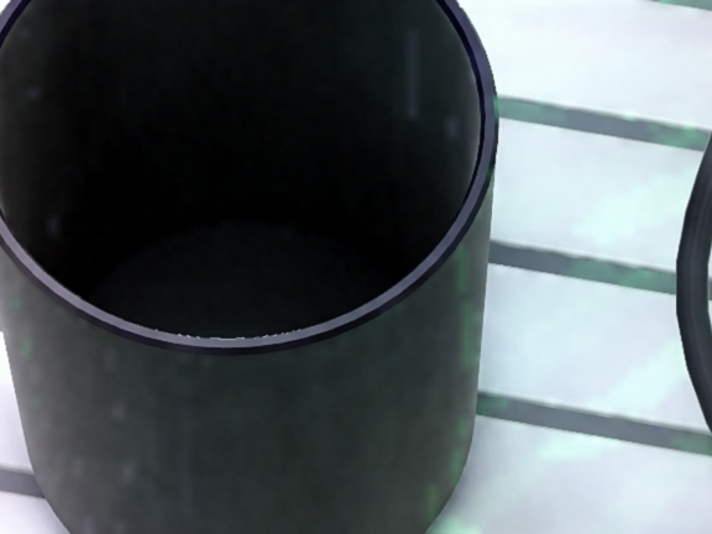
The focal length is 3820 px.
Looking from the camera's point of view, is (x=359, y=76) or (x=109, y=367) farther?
(x=359, y=76)

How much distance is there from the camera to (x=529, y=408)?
2.176 ft

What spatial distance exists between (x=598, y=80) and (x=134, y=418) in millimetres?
147

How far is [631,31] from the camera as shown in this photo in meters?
0.699

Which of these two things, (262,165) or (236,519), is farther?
(262,165)

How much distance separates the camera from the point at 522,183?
68.4 cm

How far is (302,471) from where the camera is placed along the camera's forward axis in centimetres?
59.5

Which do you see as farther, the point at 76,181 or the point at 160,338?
the point at 76,181

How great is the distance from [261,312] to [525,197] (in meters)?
0.053

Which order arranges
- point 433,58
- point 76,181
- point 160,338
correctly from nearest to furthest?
point 160,338 < point 433,58 < point 76,181

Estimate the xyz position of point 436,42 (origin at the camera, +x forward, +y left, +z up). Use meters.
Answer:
(0.595, -0.013, 0.035)

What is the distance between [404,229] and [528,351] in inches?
1.27

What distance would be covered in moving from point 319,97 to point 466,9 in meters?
0.072

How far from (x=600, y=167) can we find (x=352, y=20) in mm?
88

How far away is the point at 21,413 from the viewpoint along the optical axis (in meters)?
0.633

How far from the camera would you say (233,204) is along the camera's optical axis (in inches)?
26.48

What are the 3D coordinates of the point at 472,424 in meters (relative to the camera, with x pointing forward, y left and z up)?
(0.648, -0.020, -0.027)

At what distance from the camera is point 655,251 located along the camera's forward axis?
67.7cm

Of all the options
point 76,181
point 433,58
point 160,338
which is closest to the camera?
point 160,338

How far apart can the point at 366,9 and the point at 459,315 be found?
54 millimetres

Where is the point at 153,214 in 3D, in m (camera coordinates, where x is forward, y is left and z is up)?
(0.668, 0.035, 0.009)

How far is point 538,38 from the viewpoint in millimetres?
698

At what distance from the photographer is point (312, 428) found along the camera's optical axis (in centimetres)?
58.2
